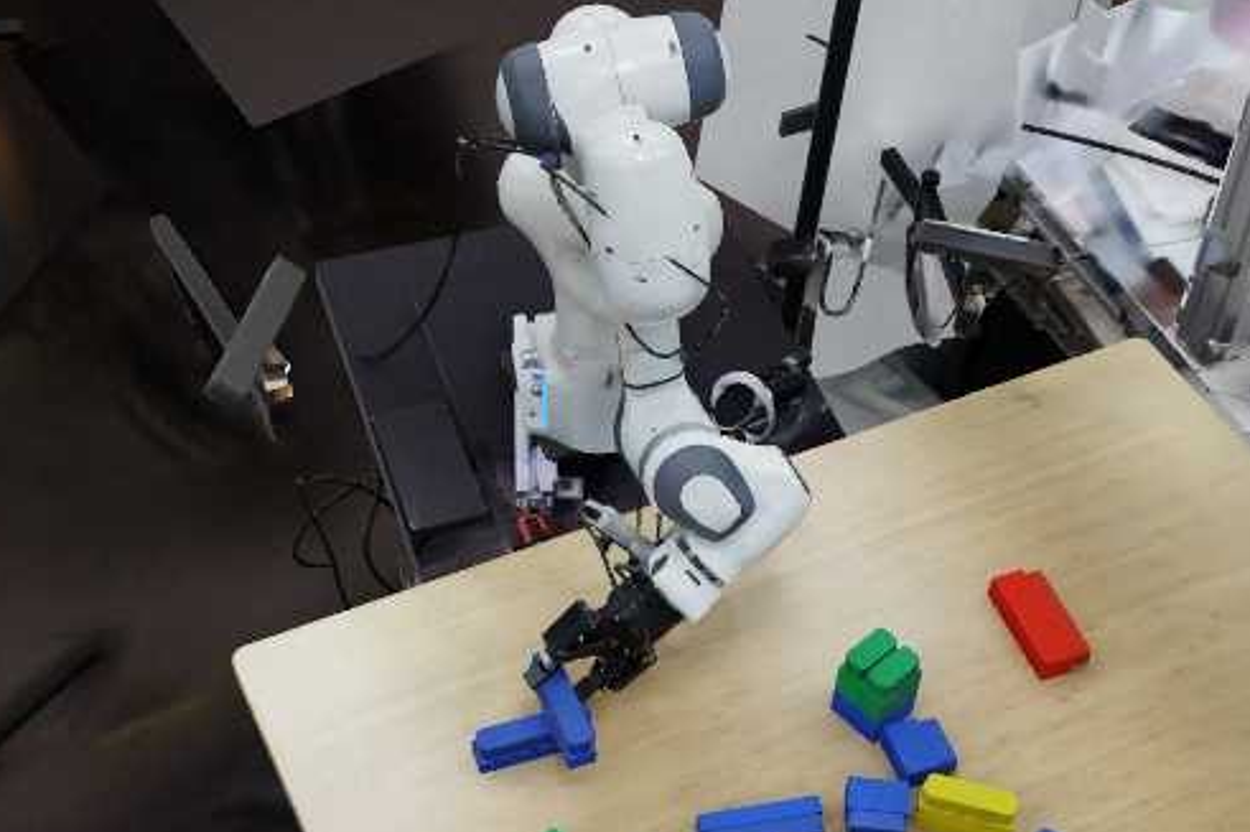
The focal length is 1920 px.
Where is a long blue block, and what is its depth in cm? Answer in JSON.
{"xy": [574, 744], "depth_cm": 194.3}
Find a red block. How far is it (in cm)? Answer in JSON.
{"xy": [1065, 647], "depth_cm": 208.9}
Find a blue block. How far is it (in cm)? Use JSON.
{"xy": [917, 762], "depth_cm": 198.9}
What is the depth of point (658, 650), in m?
2.117
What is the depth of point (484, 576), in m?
2.182
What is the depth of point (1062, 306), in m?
2.873
